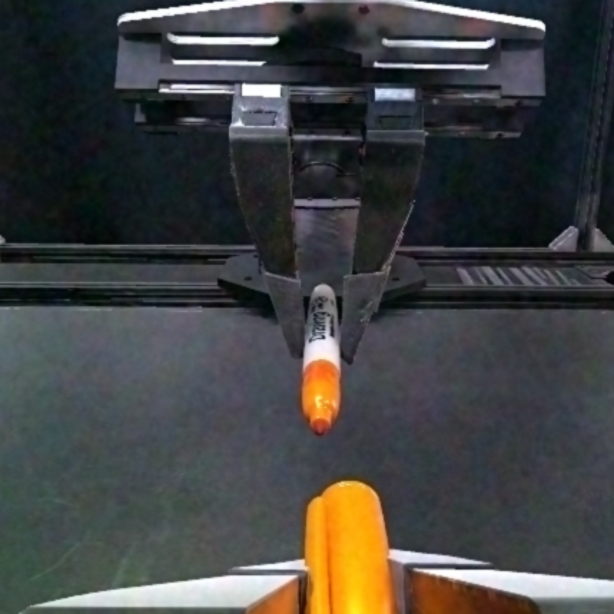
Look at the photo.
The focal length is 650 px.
Q1. What's the distance to the point at (452, 470) from the camera position? Measure in centimeters.
A1. Around 35.6 cm.

Q2. Given the point at (166, 580) and the marker pen at (319, 402), return the one farther from the camera.
A2. The point at (166, 580), it's more distant.

Q3. For this image, determine the depth of the orange pen cap at (341, 610). Measure in centimeters.
A3. That's 9.7 cm.

Q4. How far is the marker pen at (319, 402) from the orange pen cap at (341, 610)? Measure in centimeters.
A4. 8.3 cm or so.

Q5. How far into the scene is the point at (274, 239), counting from the camera? Measure in centimeters.
A5. 21.8 cm.

Q6. Do you think the point at (295, 521) or the point at (65, 43) is closer to the camera?
A6. The point at (295, 521) is closest.

